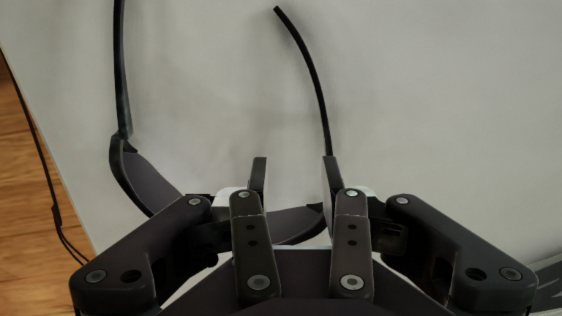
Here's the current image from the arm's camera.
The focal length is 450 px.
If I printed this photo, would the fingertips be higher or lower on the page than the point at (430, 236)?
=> higher
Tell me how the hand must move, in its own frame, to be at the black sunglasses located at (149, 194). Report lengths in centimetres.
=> 8.7 cm left; 3.5 cm down; 4.3 cm forward
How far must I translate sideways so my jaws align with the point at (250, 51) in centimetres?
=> 2.4 cm left
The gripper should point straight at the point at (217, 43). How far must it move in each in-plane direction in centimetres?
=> 4.2 cm left; 5.3 cm up
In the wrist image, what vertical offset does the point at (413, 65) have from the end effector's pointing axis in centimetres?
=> 4.1 cm up
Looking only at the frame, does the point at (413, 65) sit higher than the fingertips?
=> yes
